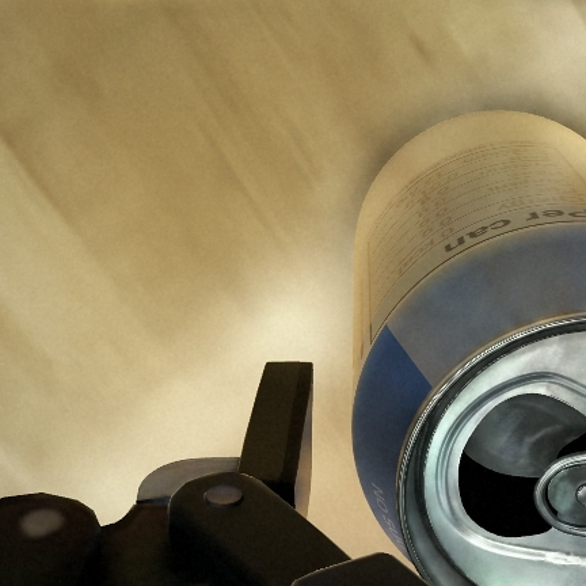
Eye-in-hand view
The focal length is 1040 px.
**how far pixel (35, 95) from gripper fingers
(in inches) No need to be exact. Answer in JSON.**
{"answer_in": 6}

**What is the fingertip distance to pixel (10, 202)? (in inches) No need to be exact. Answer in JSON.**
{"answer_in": 6}

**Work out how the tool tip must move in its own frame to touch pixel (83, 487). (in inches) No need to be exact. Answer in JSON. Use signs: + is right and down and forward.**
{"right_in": -4, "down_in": 3, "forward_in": 4}

